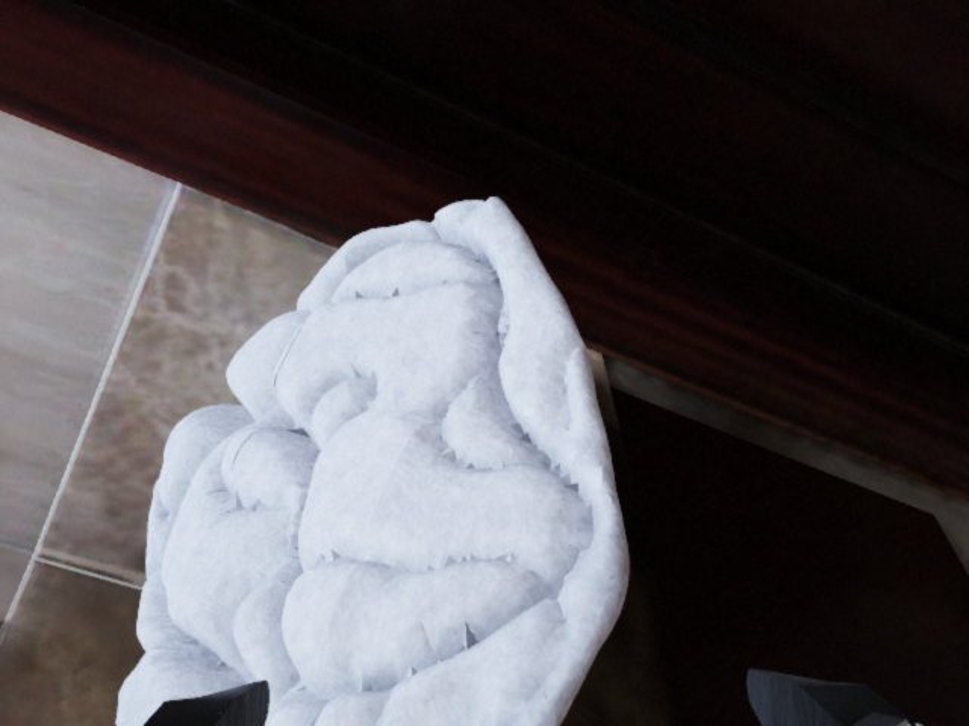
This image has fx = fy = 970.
approach-axis distance from the jaw tips to the spot at (212, 413)	12 inches
the spot at (660, 525) ahead of fingertips along the gripper's axis	17 inches
distance, fingertips to the spot at (244, 434)	10 inches
